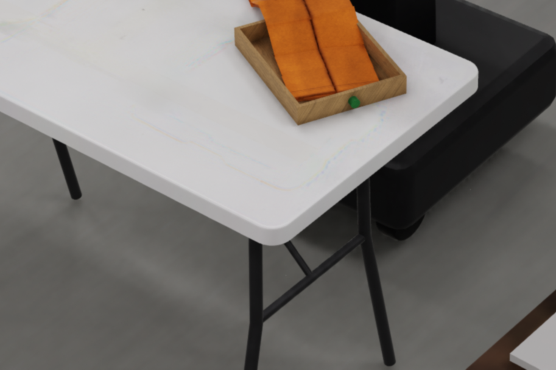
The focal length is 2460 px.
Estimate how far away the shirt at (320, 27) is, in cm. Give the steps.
Real size ≈ 16.7 cm
Opposite edges: (271, 45), (356, 16)
Size in the image = √((356 − 271)² + (45 − 16)²) = 90 px
Depth = focal length × real size / size in the image = 2460 × 16.7 / 90 = 456.5 cm
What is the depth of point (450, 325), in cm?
502.6
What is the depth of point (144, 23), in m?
4.59
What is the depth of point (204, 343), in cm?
499.9
